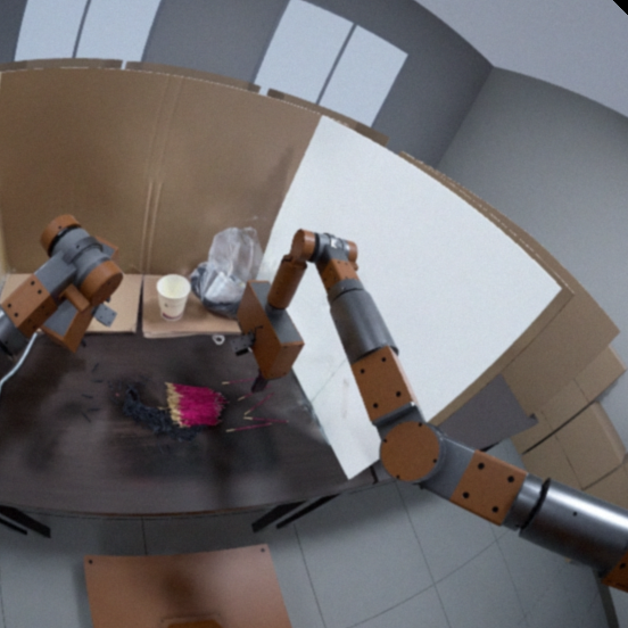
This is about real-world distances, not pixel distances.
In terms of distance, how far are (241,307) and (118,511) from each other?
0.420 meters

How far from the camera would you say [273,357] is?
1.603 feet

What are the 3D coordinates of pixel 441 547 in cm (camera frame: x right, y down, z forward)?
(67.3, 117.2, 120.0)

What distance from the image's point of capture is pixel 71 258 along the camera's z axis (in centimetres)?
22.4

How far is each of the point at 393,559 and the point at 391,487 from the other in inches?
14.95

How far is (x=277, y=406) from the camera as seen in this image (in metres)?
0.625

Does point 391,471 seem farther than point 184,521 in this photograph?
No

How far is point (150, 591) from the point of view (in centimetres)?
52.5

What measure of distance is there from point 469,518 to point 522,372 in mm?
990

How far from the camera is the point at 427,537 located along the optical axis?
122.6 centimetres

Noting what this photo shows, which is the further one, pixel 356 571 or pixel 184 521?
pixel 356 571

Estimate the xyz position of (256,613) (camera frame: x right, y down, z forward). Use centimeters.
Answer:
(-15.1, 83.9, 58.7)

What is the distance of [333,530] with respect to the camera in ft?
3.674

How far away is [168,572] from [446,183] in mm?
1178

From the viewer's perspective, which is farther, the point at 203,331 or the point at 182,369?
the point at 203,331

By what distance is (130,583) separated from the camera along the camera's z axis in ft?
1.690

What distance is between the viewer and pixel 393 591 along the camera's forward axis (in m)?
0.965
